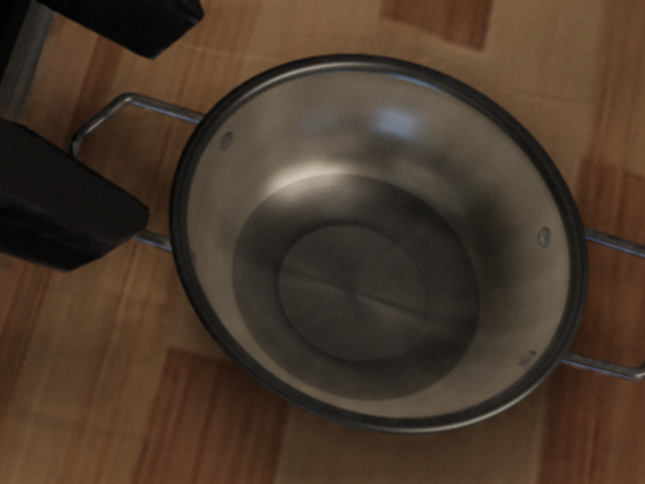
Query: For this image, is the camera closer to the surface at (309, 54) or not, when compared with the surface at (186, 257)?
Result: No
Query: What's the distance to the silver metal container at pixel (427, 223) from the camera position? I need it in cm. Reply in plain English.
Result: The silver metal container at pixel (427, 223) is at a depth of 41.2 cm.
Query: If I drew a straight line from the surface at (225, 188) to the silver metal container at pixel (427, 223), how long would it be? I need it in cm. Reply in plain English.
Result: A string stretched from the surface at (225, 188) to the silver metal container at pixel (427, 223) would measure 5.3 cm.
